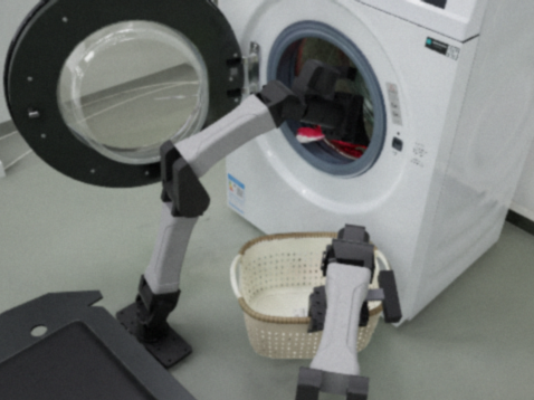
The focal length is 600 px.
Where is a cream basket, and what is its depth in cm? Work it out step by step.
Pixel: (276, 306)
Endpoints: (268, 357), (286, 232)
Size in the image = sqrt((286 - 268)^2 + (357 - 232)^2) = 126 px
True size: about 25.9 cm
Depth = focal length * true size / size in the image = 600 * 25.9 / 126 = 123.3 cm
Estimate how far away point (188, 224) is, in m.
1.174
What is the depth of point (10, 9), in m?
1.727
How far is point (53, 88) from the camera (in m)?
1.161
